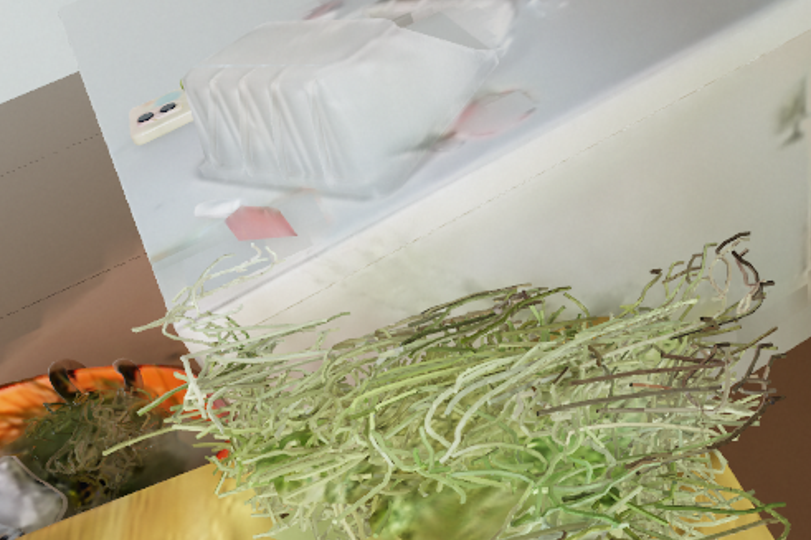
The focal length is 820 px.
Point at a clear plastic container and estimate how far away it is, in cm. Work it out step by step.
Location: (278, 114)
Edges: (182, 84), (455, 116)
Apparent size = sqrt((455 - 182)**2 + (116 - 84)**2) = 275 px
Actual size ~ 22.2 cm
Depth = focal length * actual size / apparent size = 820 * 22.2 / 275 = 66.2 cm
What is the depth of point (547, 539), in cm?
26.5
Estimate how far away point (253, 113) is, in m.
0.639
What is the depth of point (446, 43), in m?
0.677
